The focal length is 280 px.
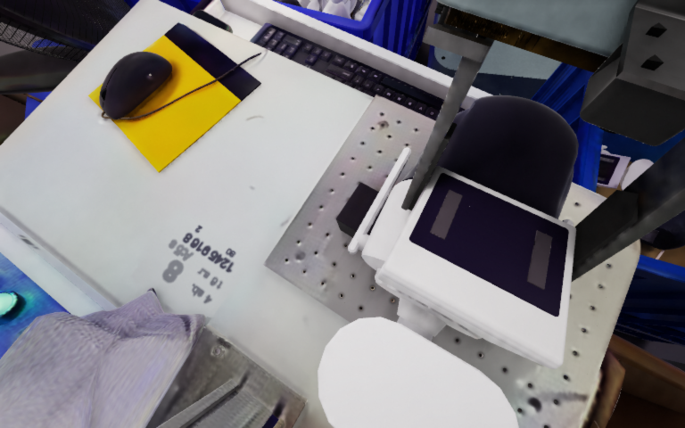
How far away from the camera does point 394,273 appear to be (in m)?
0.138

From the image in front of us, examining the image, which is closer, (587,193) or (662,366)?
(587,193)

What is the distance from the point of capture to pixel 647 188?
0.131 meters

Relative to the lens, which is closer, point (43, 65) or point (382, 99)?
point (382, 99)

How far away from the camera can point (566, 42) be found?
10.0 cm

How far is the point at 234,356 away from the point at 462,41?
32.4 cm

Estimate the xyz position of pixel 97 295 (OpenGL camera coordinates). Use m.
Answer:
(-0.287, -0.096, -0.327)

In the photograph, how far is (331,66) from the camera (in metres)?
0.468

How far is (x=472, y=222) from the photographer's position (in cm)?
15.6

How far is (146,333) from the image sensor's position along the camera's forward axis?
0.264 metres

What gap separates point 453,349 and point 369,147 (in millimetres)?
244

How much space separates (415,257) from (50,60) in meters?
1.070

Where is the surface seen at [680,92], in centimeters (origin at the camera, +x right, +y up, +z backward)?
(8.5, 3.1, -7.0)

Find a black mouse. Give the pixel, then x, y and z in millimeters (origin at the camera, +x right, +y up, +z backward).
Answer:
(127, 79), at (-293, 183, -380)

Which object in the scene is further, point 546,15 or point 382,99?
point 382,99

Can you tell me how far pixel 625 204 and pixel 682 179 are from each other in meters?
0.023

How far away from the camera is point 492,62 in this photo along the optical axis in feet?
2.918

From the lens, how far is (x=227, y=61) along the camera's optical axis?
0.416 m
